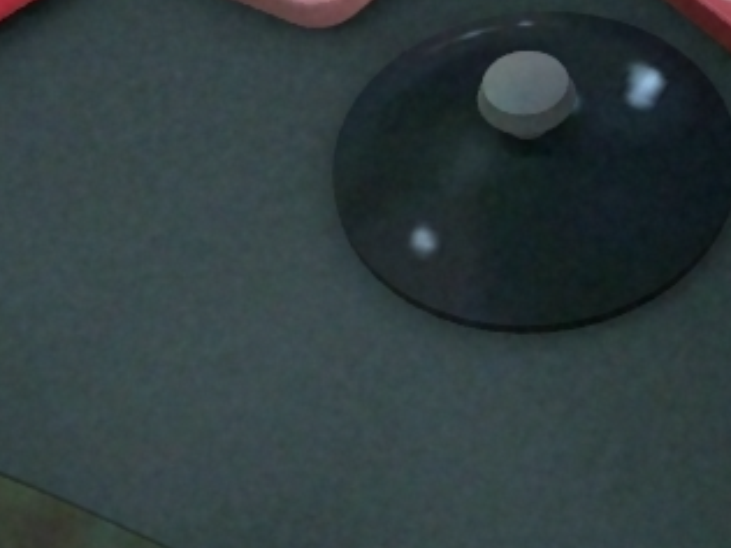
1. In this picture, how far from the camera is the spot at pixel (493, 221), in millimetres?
487 millimeters
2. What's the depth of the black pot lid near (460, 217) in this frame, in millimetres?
490 millimeters
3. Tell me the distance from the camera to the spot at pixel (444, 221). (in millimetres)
490 millimeters
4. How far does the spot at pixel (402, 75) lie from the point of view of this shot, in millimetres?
531 millimeters
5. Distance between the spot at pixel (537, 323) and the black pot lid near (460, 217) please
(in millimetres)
38 millimeters
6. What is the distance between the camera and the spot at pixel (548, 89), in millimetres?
483 millimeters
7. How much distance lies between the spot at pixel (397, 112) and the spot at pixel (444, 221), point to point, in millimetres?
45 millimeters
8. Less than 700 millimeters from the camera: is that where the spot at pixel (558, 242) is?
yep
